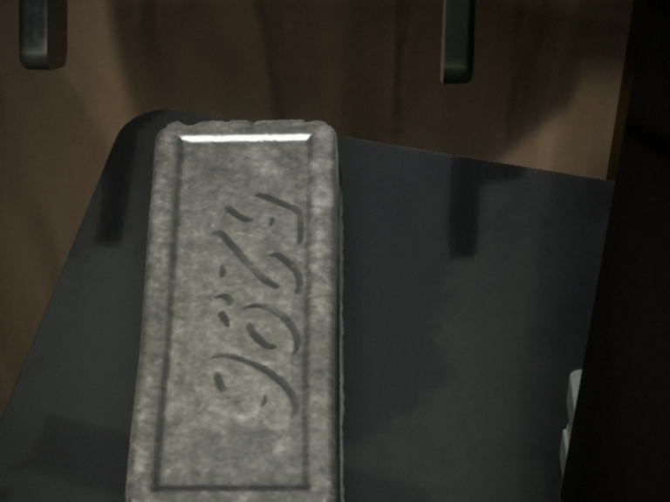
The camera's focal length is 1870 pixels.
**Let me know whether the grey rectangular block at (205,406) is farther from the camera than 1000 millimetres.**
no

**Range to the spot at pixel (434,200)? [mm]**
Relative to the camera, the spot at pixel (434,200) sits at a depth of 535 millimetres.

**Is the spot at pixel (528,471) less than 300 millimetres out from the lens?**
no

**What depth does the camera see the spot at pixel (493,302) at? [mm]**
From the viewpoint of this photo, the spot at pixel (493,302) is 513 millimetres away.

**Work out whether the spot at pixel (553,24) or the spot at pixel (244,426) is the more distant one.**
Of the spot at pixel (553,24) and the spot at pixel (244,426), the one sitting further away is the spot at pixel (553,24).

